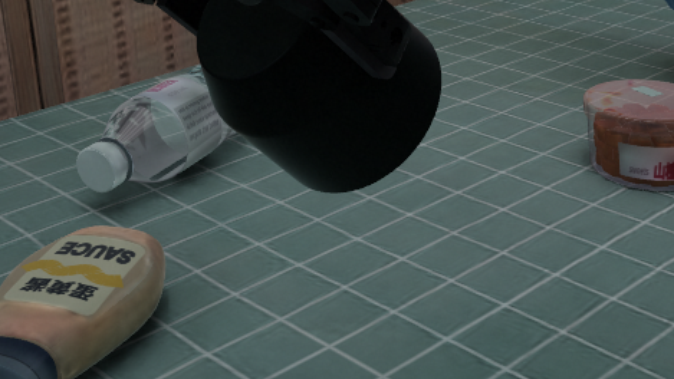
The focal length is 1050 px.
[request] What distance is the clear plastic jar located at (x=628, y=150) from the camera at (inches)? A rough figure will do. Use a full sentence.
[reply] In camera coordinates, the clear plastic jar located at (x=628, y=150) has a depth of 27 in.
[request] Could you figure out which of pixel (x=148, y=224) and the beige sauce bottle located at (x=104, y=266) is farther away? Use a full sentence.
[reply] Looking at pixel (x=148, y=224) and the beige sauce bottle located at (x=104, y=266), the one further back is pixel (x=148, y=224).
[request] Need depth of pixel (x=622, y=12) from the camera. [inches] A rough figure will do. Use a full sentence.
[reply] In this image, the depth of pixel (x=622, y=12) is roughly 44 in.
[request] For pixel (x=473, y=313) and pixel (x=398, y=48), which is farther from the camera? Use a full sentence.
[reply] Between pixel (x=473, y=313) and pixel (x=398, y=48), the greater distance from the camera belongs to pixel (x=473, y=313).
